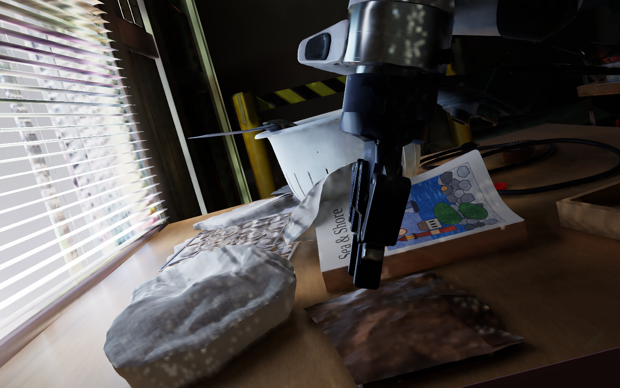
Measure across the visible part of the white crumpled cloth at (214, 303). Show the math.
Physical size ≈ 17.1 cm
Endpoints: (112, 366), (288, 259)
Apparent size = √((288 - 112)² + (366 - 259)²) = 206 px
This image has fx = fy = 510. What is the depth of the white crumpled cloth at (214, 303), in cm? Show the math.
Distance = focal length · physical size / apparent size = 510 · 17.1 / 206 = 42.3 cm
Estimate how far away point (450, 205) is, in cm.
53.8
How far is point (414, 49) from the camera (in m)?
0.384
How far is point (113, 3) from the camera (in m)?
1.337
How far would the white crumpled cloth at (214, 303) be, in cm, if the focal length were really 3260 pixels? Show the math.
Distance = focal length · physical size / apparent size = 3260 · 17.1 / 206 = 270.6 cm
